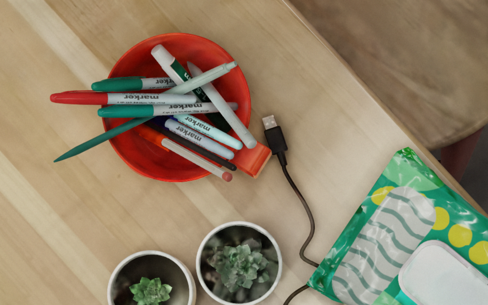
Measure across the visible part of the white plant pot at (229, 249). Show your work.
True size ~ 8.0 cm
Edges: (195, 262), (282, 262)
Apparent size = 282 - 195 = 87 px
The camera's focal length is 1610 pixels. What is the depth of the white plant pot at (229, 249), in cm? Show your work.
Distance from the camera = focal length * true size / apparent size = 1610 * 8.0 / 87 = 148.0 cm
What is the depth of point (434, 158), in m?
1.568
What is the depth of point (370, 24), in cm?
190.1
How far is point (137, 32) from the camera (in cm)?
158.7
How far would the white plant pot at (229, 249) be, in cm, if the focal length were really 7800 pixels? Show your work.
Distance from the camera = focal length * true size / apparent size = 7800 * 8.0 / 87 = 717.2 cm
